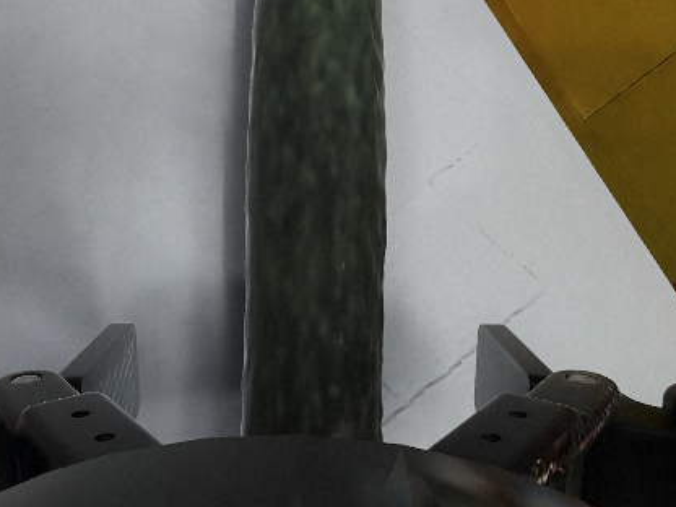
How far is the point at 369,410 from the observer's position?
0.534 ft

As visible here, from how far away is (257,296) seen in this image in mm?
170

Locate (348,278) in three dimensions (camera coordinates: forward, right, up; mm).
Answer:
(166, 2, -6)

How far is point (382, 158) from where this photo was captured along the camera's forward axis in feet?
0.608

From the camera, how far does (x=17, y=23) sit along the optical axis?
20.7cm

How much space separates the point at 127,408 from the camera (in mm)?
153

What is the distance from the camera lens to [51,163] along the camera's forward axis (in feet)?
0.643

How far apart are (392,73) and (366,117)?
6.3 cm

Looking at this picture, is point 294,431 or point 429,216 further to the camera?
point 429,216

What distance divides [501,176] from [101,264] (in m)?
0.132

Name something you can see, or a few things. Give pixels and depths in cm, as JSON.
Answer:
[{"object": "green cucumber", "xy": [291, 309], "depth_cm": 16.3}]

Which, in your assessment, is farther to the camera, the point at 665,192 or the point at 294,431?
the point at 665,192

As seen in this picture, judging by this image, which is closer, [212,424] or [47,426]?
[47,426]

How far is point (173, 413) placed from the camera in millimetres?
184

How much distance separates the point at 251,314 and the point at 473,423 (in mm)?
91

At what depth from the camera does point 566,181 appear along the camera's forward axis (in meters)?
0.243

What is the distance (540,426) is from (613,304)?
15.7 cm

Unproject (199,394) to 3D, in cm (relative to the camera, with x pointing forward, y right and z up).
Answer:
(18.7, -3.8, -3.8)
